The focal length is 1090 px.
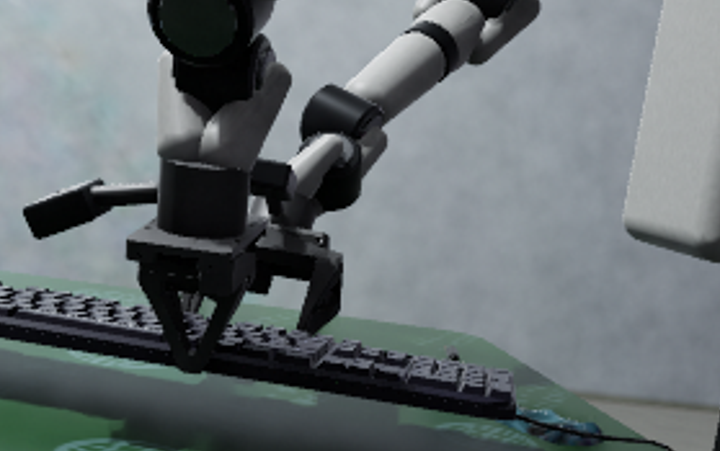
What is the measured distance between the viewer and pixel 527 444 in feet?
2.830

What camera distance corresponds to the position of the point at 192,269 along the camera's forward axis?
2.318 ft

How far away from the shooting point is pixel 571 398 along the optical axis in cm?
107.2

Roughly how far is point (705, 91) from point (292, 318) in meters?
0.609

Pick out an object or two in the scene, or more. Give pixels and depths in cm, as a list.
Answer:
- black keyboard [241, 344]: 78.2 cm

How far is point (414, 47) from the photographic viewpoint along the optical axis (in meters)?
1.102

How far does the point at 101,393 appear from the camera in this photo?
821 millimetres

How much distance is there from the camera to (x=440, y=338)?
1.295 m

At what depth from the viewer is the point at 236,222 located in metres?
0.705

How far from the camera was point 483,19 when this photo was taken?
1.177 metres

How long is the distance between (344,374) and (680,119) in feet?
1.106

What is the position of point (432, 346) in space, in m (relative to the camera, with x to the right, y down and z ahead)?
(0.083, 0.137, 1.235)

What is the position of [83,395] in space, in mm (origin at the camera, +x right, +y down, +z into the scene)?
(-195, 122, 806)
